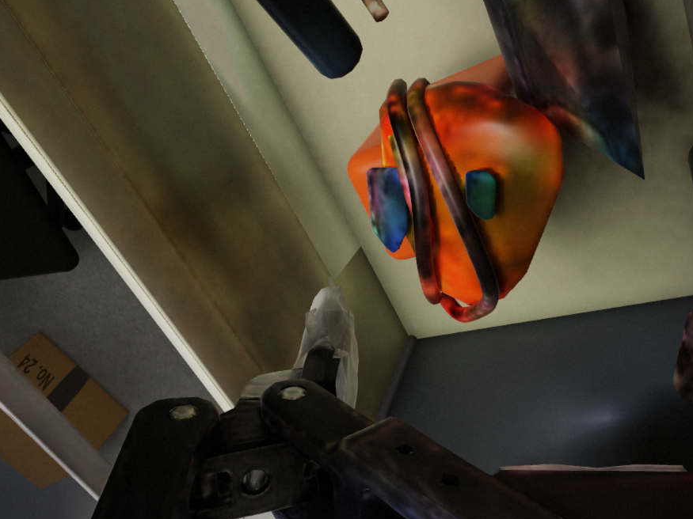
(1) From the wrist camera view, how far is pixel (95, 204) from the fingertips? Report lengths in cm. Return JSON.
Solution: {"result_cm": 16.3}
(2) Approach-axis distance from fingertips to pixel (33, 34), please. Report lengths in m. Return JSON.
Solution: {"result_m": 0.095}
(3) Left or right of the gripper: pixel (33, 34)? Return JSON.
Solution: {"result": "left"}
